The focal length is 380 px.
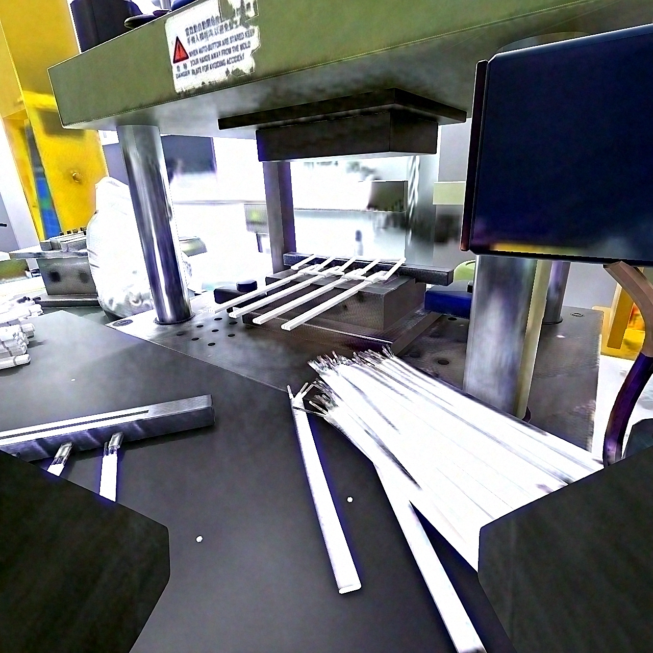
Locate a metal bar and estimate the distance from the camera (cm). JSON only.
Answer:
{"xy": [440, 279], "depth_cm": 37.1}

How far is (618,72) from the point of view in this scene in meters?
0.086

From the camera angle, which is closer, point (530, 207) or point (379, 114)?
point (530, 207)

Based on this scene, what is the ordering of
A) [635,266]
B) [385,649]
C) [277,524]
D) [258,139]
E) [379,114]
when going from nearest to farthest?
[635,266]
[385,649]
[277,524]
[379,114]
[258,139]

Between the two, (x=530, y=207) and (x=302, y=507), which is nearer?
(x=530, y=207)

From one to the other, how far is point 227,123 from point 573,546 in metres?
0.381

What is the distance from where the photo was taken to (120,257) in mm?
612

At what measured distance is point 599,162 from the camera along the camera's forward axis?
93 mm

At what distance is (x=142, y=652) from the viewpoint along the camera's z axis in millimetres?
131

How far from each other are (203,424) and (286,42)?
227mm

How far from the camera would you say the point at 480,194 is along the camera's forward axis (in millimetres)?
111

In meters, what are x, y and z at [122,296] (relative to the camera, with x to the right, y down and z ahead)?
(-0.327, -0.048, 0.607)

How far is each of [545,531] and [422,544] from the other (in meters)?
0.122

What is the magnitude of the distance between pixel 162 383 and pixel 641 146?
0.313 meters

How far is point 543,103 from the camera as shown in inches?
3.76

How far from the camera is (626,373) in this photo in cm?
37.9

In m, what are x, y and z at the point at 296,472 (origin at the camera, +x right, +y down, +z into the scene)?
(-0.017, 0.080, 0.209)

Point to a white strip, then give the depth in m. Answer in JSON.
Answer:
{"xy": [319, 491], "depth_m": 0.190}

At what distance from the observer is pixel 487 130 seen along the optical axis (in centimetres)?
10.4
